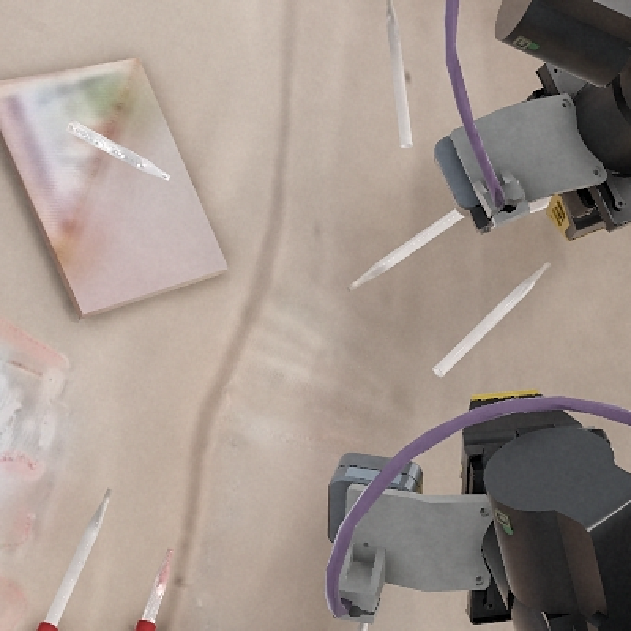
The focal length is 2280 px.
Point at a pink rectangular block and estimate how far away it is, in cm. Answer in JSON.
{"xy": [126, 209], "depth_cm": 123.7}
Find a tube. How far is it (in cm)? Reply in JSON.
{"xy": [398, 54], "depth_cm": 132.0}
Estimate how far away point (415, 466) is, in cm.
108.7
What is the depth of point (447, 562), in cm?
108.1
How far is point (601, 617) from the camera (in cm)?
95.7
